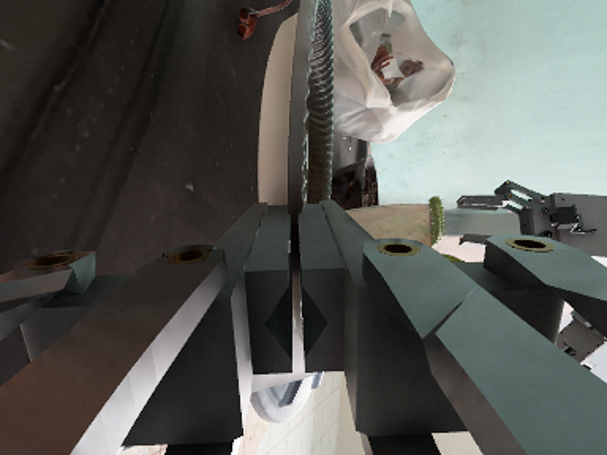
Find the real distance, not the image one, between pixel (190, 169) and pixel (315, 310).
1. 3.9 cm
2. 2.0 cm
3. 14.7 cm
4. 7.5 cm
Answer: 3
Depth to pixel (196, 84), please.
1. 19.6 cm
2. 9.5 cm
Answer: 1
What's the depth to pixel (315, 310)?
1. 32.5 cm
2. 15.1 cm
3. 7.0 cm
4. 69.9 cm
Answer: 3
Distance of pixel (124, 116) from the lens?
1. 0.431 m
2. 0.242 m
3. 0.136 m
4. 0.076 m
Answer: 3
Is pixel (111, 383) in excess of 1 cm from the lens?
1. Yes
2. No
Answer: 1
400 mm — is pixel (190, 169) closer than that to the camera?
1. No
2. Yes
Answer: 2
